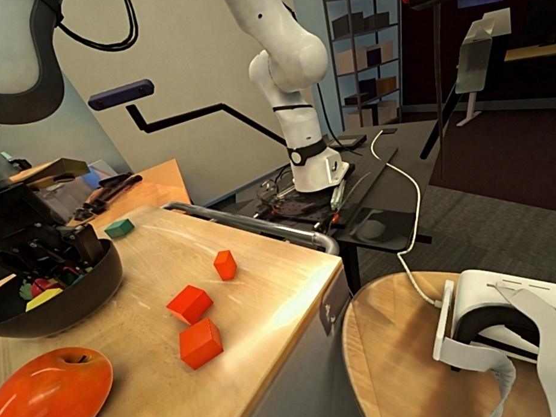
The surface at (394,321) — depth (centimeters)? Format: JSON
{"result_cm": 29.7}
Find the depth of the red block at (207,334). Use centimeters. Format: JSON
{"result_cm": 25.0}
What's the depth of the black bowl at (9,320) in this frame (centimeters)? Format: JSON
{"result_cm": 33.8}
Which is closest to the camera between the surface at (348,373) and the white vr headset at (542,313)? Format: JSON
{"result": "white vr headset at (542,313)"}
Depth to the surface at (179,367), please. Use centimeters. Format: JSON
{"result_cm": 26.2}
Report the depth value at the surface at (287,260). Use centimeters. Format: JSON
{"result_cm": 34.4}
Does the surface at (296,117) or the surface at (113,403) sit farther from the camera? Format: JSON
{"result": "surface at (296,117)"}
